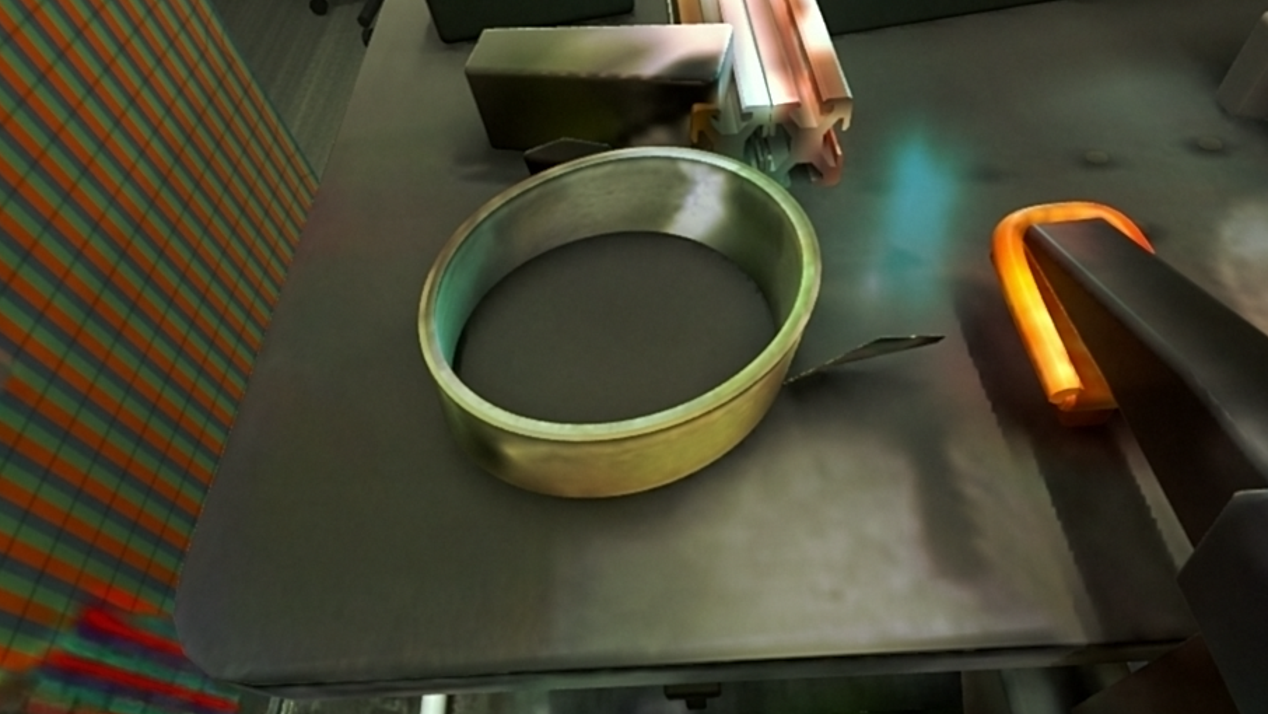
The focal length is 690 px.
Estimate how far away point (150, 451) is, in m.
0.70
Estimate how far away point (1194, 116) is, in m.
0.17
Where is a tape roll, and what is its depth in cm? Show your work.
Pixel: (636, 455)
Opposite edges: (433, 384), (819, 255)
Size in pixels = √((819 − 433)² + (384 − 255)²) = 407 px
Actual size ≈ 7.8 cm
Depth = focal length × actual size ÷ size in pixels = 690 × 7.8 ÷ 407 = 13.2 cm
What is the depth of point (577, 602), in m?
0.13
